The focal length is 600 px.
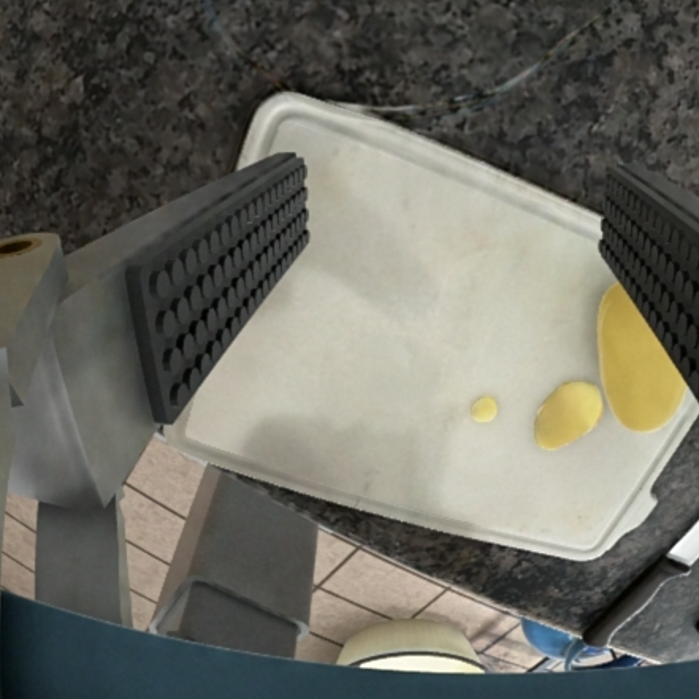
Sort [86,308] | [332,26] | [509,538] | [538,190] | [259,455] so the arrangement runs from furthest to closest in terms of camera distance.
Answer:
1. [509,538]
2. [259,455]
3. [538,190]
4. [332,26]
5. [86,308]

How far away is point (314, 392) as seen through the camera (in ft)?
1.300

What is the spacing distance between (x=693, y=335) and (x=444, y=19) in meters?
0.291

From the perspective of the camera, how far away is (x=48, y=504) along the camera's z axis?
0.059 meters

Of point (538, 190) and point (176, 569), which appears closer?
point (538, 190)

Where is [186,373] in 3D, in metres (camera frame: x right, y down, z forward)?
(-0.020, 0.003, 0.073)

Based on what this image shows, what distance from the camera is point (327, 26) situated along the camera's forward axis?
11.82 inches

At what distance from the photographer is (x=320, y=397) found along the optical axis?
1.305 feet

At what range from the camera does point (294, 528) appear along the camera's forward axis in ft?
2.255

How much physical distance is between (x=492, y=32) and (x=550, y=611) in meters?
0.490

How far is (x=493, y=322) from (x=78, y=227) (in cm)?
27.7

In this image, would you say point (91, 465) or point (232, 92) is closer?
point (91, 465)

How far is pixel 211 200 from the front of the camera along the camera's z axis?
84 millimetres

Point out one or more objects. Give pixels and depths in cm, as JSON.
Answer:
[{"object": "yellow potato slice", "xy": [555, 431], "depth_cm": 40.0}]

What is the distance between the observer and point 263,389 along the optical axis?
1.303ft

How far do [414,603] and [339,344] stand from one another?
1684mm

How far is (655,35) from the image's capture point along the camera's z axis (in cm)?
28.7

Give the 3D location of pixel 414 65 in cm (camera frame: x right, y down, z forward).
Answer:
(3.4, -15.9, 30.8)
